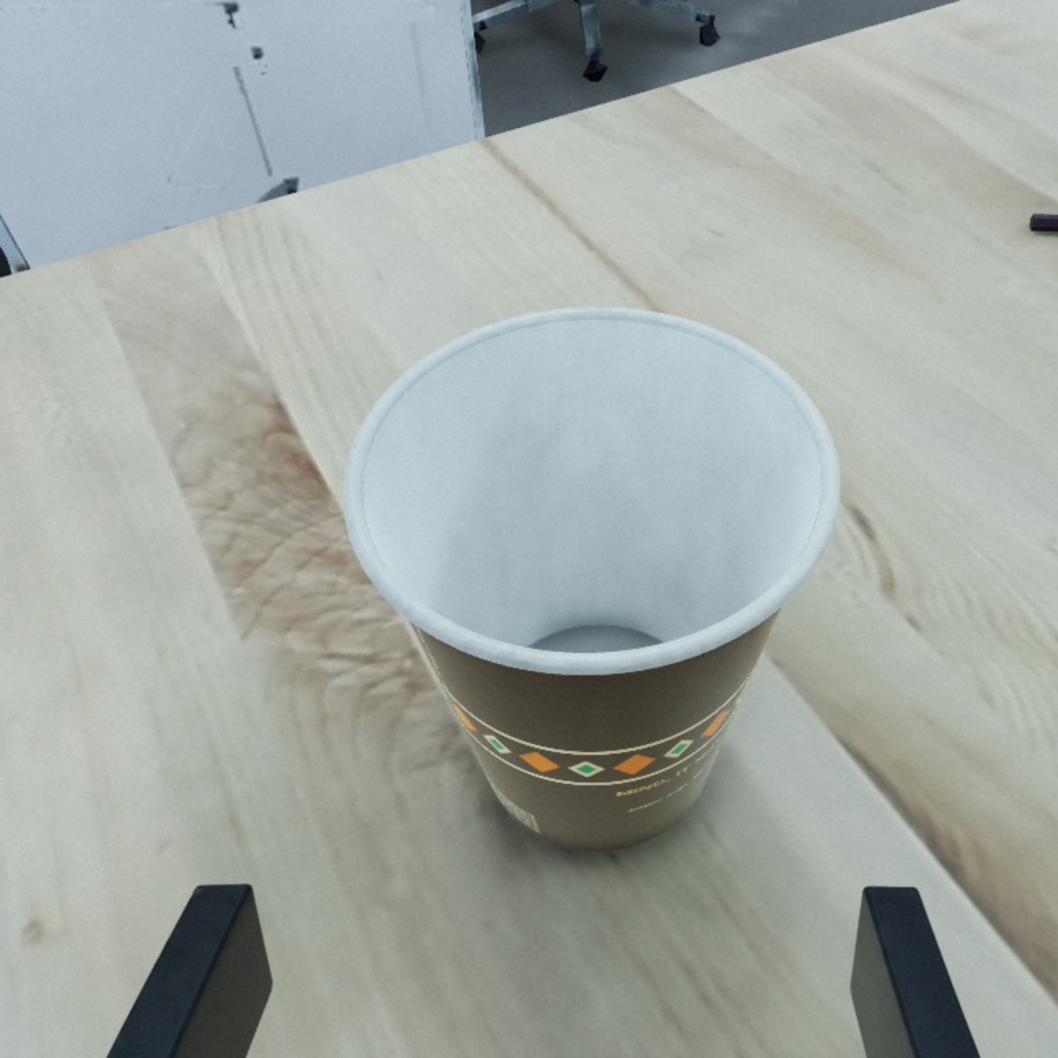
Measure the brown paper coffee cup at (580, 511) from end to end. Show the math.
Physical size ≈ 9.5 cm
Edges: (465, 735), (681, 317)
Apparent size = √((681 − 465)² + (735 − 317)²) = 471 px
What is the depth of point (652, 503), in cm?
23.0
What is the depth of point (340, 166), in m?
1.63
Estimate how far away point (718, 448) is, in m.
0.21
